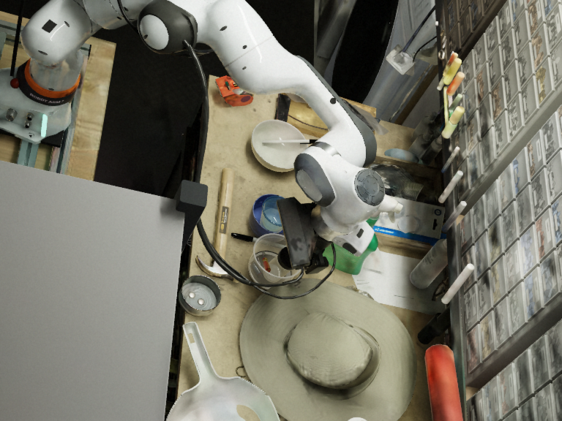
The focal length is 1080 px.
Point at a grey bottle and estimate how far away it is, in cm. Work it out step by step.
Position in the image: (424, 272)
Edge pixels: (424, 257), (441, 271)
Apparent span = √((441 - 424)² + (271 - 257)²) = 22 px
True span ≈ 5.0 cm
Depth = focal length · true span / apparent span = 1080 · 5.0 / 22 = 245.5 cm
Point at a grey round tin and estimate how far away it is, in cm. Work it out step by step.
Position in the image: (211, 294)
Edge pixels: (190, 314), (209, 277)
Apparent span = √((209 - 190)² + (314 - 277)²) = 42 px
True span ≈ 9.1 cm
Depth = focal length · true span / apparent span = 1080 · 9.1 / 42 = 234.0 cm
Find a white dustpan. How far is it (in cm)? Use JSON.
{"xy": [215, 398], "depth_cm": 217.5}
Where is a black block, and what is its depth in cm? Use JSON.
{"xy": [283, 112], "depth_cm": 264.5}
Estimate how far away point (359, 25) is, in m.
3.450
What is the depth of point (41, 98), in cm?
238.4
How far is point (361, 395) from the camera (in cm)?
222.8
